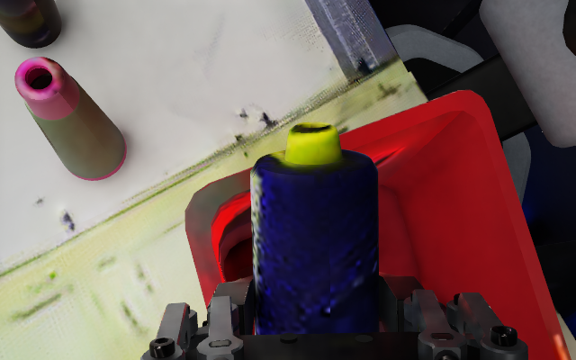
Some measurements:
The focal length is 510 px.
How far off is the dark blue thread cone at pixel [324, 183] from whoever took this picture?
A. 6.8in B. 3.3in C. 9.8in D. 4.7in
A. 6.8in
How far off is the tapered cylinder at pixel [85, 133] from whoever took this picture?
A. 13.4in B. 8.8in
A. 13.4in
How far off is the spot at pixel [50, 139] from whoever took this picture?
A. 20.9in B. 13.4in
B. 13.4in
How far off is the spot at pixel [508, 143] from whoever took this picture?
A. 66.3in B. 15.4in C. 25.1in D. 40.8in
D. 40.8in
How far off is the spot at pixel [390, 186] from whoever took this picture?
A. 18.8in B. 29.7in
A. 18.8in
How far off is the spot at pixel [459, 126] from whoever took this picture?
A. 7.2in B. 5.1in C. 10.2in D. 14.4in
D. 14.4in
